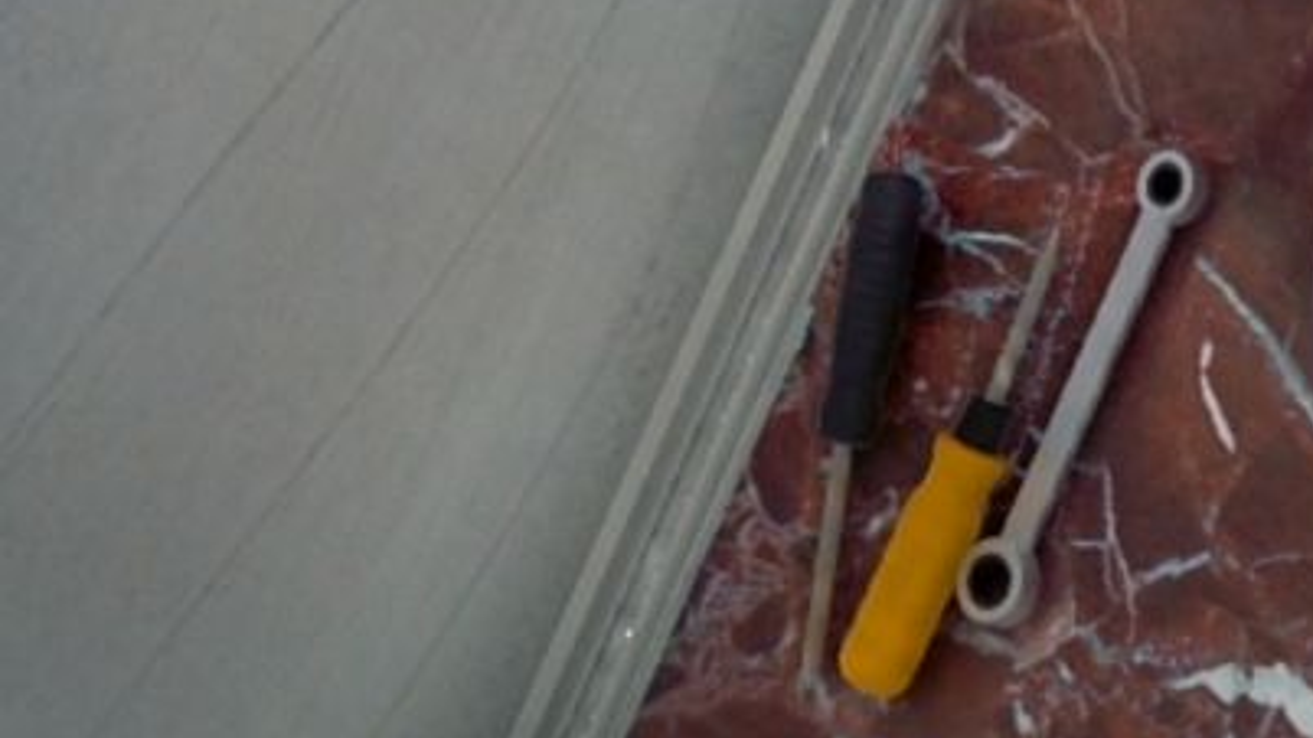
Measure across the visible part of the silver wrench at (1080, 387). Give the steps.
Physical size ≈ 14.0 cm
Endpoints: (981, 623), (1181, 150)
Size in pixels = √((1181 − 981)² + (623 − 150)²) = 514 px
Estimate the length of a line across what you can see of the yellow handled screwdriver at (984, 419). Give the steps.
Physical size ≈ 13.1 cm
Endpoints: (864, 692), (1057, 257)
Size in pixels = √((1057 − 864)² + (692 − 257)²) = 476 px
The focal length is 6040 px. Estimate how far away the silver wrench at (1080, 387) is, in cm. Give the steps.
Distance from the camera = focal length × physical size ÷ size in pixels = 6040 × 14.0 ÷ 514 = 164.5 cm
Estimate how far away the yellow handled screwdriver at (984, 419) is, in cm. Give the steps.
Distance from the camera = focal length × physical size ÷ size in pixels = 6040 × 13.1 ÷ 476 = 166.2 cm
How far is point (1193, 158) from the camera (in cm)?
163.4
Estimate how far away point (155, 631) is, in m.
1.696
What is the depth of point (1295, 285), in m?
1.615
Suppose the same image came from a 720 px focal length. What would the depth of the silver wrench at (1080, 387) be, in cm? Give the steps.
Distance from the camera = focal length × physical size ÷ size in pixels = 720 × 14.0 ÷ 514 = 19.6 cm
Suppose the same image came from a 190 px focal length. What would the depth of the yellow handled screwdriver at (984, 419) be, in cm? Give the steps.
Distance from the camera = focal length × physical size ÷ size in pixels = 190 × 13.1 ÷ 476 = 5.2 cm
